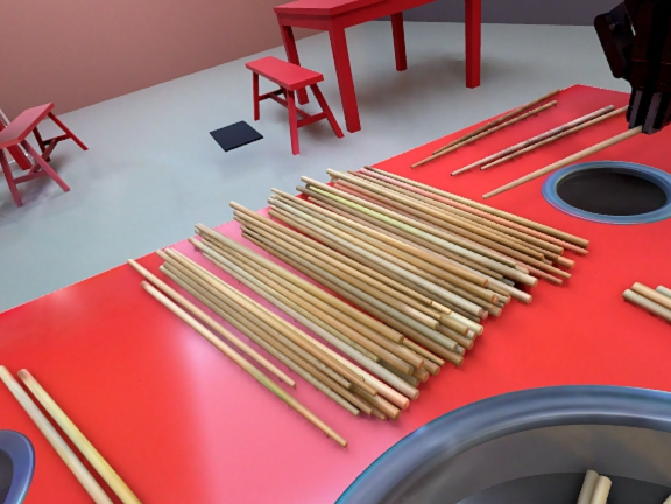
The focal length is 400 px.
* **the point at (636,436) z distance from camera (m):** 0.24
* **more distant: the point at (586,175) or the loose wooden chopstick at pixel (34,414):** point at (586,175)
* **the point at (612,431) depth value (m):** 0.24
